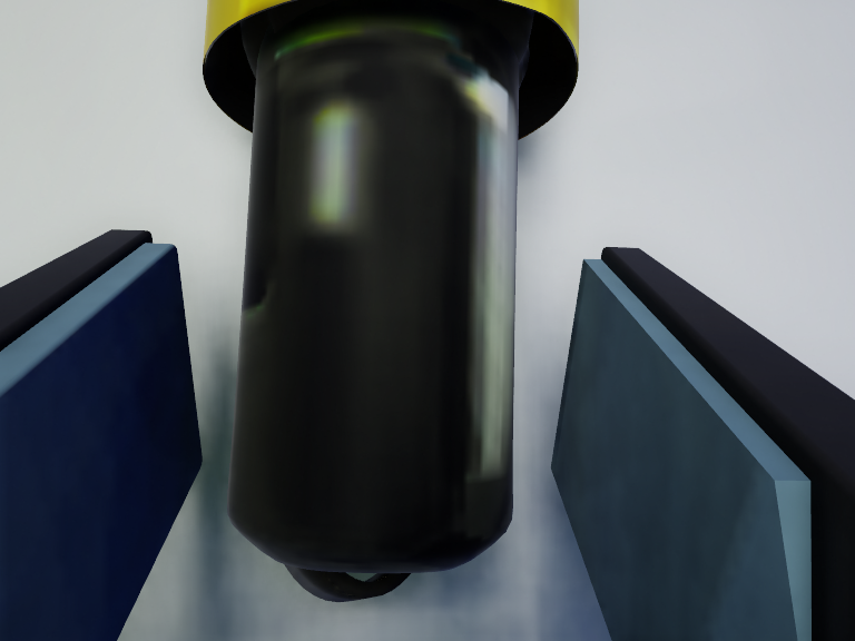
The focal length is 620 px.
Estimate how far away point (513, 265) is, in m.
0.07
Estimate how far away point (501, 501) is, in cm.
6.5
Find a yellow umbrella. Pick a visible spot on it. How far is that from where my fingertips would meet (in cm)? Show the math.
Where the fingertips would meet: pixel (378, 365), depth ≈ 7.2 cm
Yellow umbrella: pixel (379, 333), depth ≈ 5.8 cm
Ahead = object depth − fingertip depth = 5.8 − 7.2 = -1.4 cm
Right of the fingertips ≈ 0.1 cm
Down from the fingertips ≈ -0.4 cm
Distance = √(ahead² + right² + down²) = √((-1.4)² + 0.1² + (-0.4)²) = 1.5 cm
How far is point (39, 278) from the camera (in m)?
0.05
